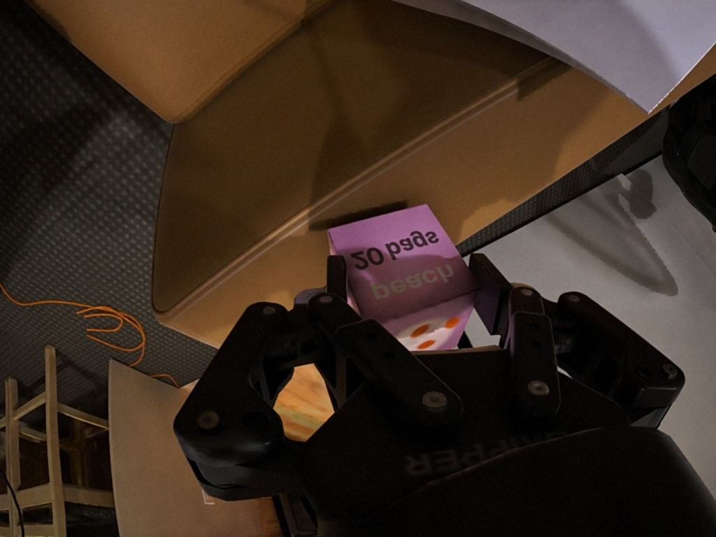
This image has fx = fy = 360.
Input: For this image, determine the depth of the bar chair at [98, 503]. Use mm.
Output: 917
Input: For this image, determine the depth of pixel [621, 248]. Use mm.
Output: 1271
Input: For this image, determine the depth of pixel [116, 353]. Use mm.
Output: 1267
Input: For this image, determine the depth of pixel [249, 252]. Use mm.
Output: 192
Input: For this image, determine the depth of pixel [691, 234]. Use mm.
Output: 1195
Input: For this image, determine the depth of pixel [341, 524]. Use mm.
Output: 49
